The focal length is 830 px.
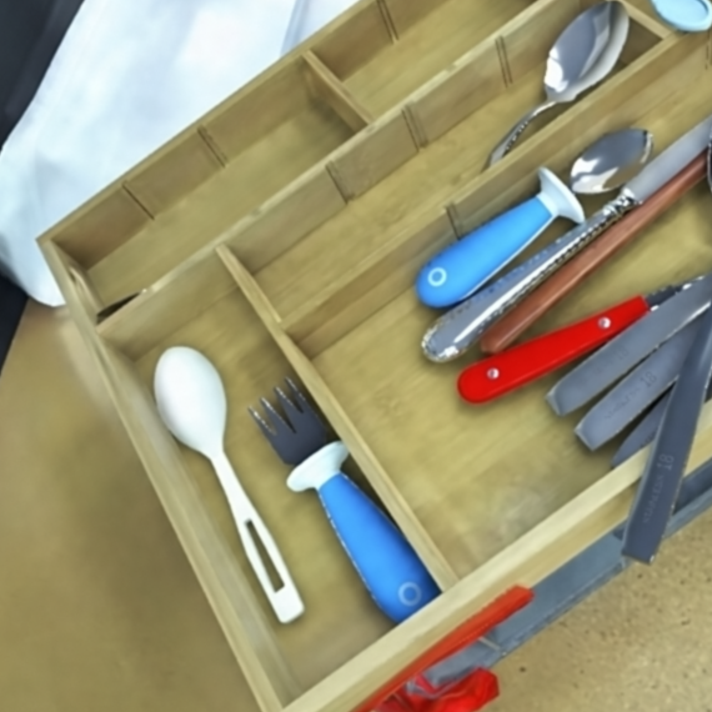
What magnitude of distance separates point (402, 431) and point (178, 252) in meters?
0.18

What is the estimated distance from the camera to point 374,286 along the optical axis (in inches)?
15.59

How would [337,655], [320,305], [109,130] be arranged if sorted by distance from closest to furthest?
[337,655] → [320,305] → [109,130]

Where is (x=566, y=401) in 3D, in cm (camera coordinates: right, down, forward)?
(9.0, 1.9, 35.9)

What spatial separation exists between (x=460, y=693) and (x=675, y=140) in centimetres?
29.7

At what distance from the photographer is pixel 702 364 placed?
313 mm

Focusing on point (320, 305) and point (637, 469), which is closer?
point (637, 469)

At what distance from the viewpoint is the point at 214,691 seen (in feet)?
1.59

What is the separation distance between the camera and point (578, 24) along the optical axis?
414 mm

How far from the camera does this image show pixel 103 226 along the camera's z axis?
1.543ft

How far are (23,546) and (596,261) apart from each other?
16.66 inches

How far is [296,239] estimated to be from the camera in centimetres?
44.5

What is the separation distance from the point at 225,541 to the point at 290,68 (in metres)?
0.26

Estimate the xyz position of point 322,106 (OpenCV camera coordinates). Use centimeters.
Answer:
(-1.9, -14.7, 48.3)

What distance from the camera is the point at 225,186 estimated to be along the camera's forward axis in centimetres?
48.1

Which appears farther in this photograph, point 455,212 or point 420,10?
point 420,10

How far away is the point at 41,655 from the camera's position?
0.53 metres
